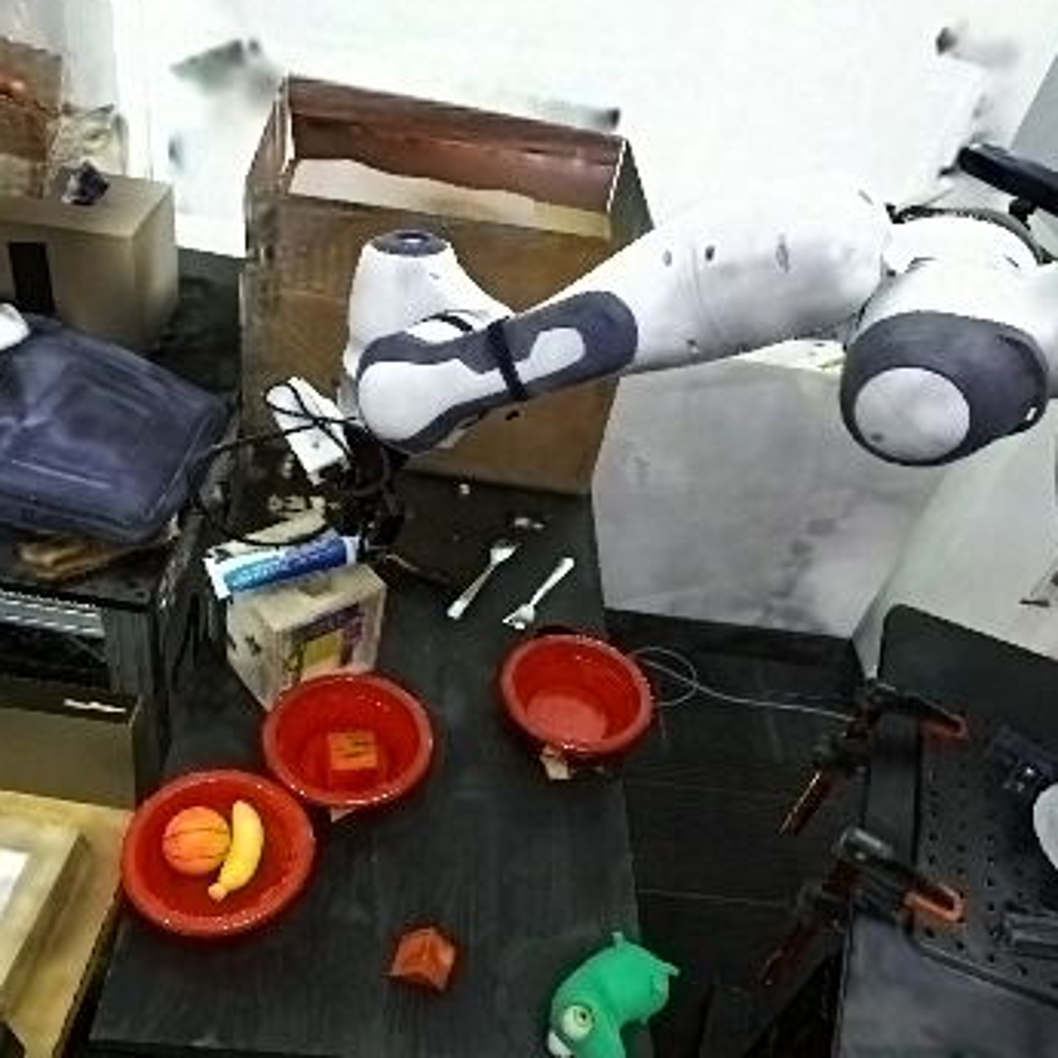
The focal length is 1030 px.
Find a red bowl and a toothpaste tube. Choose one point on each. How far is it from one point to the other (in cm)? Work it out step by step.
Red bowl: pixel (587, 694), depth ~ 124.0 cm
Toothpaste tube: pixel (262, 562), depth ~ 106.8 cm
Difference in the image plane ~ 38.8 cm
Depth difference = 124.0 - 106.8 = 17.2 cm
Straight-line distance = sqrt(difference in the image plane**2 + depth difference**2) = sqrt(38.8**2 + 17.2**2) = 42.4 cm
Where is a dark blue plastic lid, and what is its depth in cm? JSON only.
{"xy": [62, 470], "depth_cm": 114.9}
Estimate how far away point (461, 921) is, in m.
1.001
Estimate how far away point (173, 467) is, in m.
1.223
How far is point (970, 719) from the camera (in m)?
1.036
